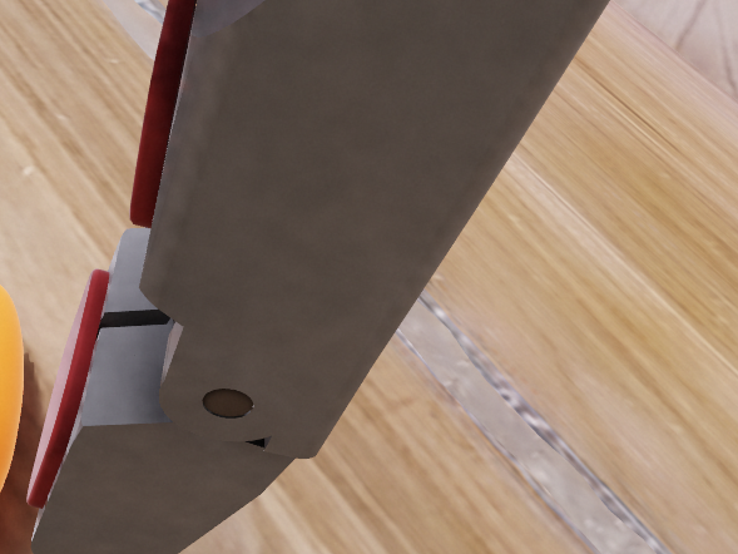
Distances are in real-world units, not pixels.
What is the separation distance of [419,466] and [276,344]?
14.8cm

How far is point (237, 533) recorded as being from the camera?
215mm

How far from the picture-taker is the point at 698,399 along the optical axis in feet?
1.024

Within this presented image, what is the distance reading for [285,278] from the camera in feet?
0.329

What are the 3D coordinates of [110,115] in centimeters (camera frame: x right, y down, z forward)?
(-7.8, -4.8, 30.8)

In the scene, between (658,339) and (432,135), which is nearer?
(432,135)

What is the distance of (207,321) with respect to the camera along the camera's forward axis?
0.105 meters

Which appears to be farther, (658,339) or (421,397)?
(658,339)

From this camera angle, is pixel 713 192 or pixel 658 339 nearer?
pixel 658 339

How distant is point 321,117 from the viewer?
0.085 meters

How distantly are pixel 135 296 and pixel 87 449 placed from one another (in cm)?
2.2

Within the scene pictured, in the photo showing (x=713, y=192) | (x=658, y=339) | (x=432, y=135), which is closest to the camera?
(x=432, y=135)

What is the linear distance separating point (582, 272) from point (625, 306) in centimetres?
1.8

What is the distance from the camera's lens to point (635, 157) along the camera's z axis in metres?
0.414

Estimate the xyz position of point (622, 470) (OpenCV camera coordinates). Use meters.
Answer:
(0.068, 0.052, 0.276)

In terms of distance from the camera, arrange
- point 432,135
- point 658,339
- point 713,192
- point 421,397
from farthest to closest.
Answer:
1. point 713,192
2. point 658,339
3. point 421,397
4. point 432,135

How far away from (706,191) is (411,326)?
181 mm

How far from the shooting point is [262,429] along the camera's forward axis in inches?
4.72

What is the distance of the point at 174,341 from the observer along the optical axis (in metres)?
0.112

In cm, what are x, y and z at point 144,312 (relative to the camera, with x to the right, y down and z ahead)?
(-3.0, 0.5, 13.5)

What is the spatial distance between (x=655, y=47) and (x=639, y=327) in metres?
0.223

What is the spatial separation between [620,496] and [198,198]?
204mm

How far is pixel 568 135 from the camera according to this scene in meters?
0.407
